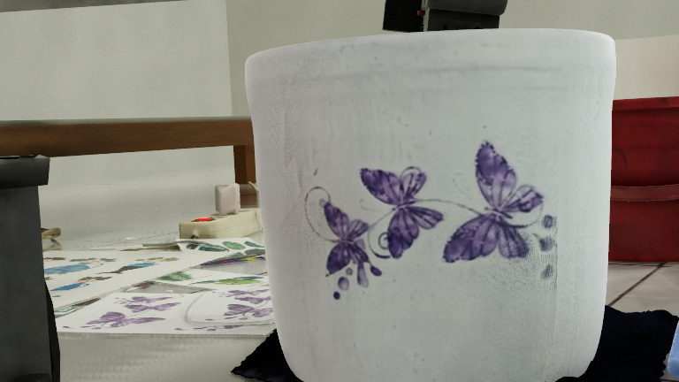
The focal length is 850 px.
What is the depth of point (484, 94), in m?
0.455
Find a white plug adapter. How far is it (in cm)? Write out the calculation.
Position in the image: (226, 200)
Edge pixels: (227, 183), (227, 214)
Span in pixels = 214 − 183 = 31 px
Actual span ≈ 4.9 cm
Depth = focal length × actual span / span in pixels = 850 × 4.9 / 31 = 134.4 cm
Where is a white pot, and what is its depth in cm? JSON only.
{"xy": [440, 265], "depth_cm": 46.6}
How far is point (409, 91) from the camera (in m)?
0.455
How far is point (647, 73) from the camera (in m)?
1.106
